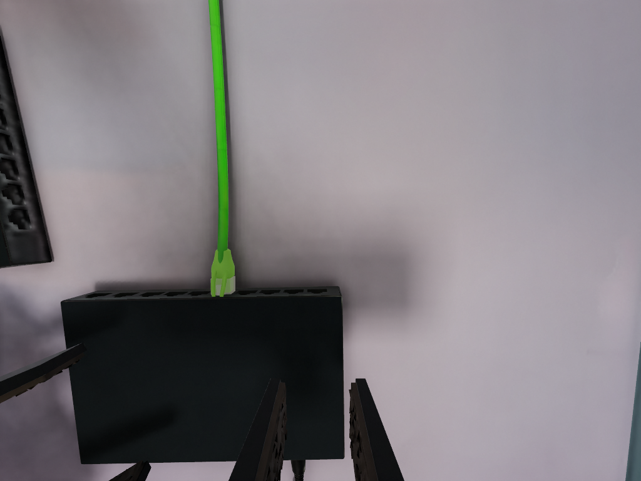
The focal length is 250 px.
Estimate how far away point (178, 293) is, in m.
0.15
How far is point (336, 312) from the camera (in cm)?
13.9
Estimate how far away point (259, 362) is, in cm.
14.2
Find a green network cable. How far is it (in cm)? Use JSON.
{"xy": [222, 203], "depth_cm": 14.2}
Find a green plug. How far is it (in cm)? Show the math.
Location: (223, 278)
Endpoints: (222, 257), (222, 296)
Apparent size = 296 - 257 = 39 px
True size: about 2.2 cm
Distance from the camera = focal length * true size / apparent size = 250 * 2.2 / 39 = 14.1 cm
